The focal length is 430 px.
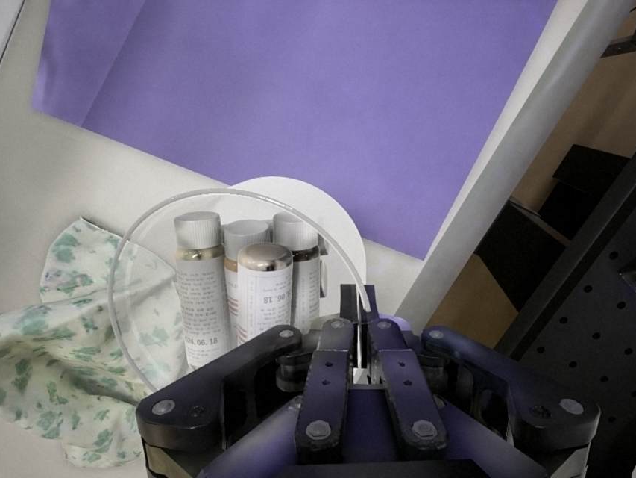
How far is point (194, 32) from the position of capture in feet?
1.006

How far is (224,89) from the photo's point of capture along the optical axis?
0.317m

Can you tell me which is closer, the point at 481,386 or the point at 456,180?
the point at 481,386

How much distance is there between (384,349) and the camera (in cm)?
14.1

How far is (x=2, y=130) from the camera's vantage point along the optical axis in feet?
1.140

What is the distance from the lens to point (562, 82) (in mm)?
296

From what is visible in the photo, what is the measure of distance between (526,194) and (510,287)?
0.632m

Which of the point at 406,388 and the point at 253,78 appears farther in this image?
the point at 253,78

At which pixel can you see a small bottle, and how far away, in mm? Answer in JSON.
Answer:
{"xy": [215, 332], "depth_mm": 212}

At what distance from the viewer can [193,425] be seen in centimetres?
11.1

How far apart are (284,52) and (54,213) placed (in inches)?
9.12

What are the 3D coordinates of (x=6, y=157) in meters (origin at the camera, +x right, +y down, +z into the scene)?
(-0.247, -0.065, 0.355)

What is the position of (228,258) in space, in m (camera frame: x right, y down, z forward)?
(-0.042, 0.009, 0.206)

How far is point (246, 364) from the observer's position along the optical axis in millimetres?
136

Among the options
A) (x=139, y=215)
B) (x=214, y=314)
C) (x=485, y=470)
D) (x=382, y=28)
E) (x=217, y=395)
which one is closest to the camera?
(x=485, y=470)

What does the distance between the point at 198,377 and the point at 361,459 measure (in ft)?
0.182

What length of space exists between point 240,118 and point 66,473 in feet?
1.370

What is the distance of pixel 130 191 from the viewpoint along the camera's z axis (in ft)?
1.159
